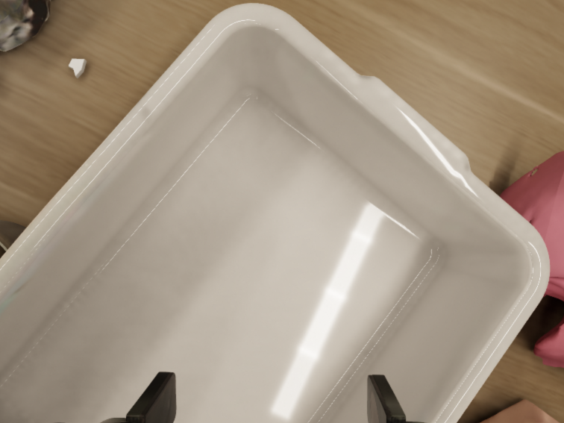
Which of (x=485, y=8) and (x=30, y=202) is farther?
(x=485, y=8)

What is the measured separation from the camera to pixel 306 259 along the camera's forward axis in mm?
328

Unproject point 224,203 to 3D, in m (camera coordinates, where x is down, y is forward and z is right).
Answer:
(-0.007, 0.320, -0.046)

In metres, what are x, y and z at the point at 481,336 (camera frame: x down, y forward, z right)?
(0.080, 0.252, 0.128)

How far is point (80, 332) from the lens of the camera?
304 millimetres

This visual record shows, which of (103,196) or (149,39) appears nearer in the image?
(103,196)

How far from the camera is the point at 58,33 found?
0.309 meters

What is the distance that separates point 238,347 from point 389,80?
0.259 meters

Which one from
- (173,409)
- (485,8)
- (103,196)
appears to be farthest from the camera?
(485,8)

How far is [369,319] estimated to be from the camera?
33.3 centimetres

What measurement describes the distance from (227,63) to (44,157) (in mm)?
167

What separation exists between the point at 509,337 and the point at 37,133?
1.196 feet

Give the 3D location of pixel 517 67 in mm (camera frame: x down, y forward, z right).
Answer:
(-131, 358, 215)

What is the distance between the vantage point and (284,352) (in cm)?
32.4

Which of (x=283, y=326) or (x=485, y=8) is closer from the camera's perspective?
(x=283, y=326)

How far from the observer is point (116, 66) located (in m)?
0.314

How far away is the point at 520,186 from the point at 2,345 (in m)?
0.405

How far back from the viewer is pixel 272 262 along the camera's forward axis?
12.76 inches

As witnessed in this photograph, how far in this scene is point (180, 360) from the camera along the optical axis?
313 mm

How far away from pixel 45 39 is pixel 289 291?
0.911 ft

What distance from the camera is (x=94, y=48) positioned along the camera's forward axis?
0.312 meters

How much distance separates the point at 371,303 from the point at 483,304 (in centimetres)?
9.1

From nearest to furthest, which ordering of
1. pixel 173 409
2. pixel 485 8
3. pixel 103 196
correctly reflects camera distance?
pixel 173 409 → pixel 103 196 → pixel 485 8
